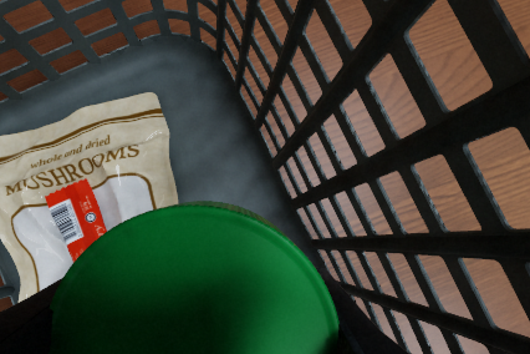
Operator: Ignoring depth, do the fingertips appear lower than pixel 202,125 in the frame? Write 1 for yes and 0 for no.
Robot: 1
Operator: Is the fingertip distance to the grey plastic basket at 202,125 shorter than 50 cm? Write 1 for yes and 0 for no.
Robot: 1
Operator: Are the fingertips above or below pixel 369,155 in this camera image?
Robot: below
